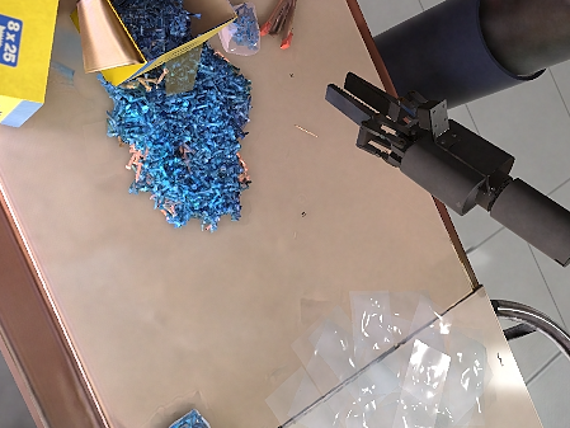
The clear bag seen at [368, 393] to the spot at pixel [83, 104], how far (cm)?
53.0 centimetres
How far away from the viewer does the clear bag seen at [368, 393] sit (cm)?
118.7 centimetres
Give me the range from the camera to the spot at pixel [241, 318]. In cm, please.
111.0 centimetres
